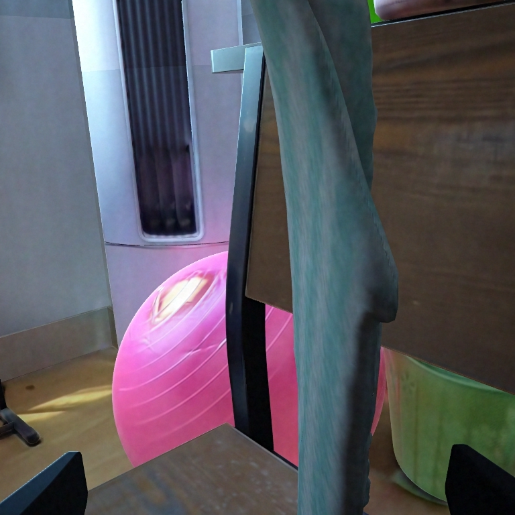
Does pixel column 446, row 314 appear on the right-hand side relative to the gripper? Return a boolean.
true
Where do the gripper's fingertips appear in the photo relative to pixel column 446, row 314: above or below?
below
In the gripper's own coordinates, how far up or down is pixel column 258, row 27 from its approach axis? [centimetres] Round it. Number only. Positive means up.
9
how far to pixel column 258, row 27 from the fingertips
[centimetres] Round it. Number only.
10
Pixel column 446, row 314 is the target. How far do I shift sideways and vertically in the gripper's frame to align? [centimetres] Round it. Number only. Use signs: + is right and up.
[10, -5]
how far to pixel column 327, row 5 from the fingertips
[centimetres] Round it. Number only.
11
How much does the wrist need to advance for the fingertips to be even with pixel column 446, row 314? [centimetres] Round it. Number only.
17
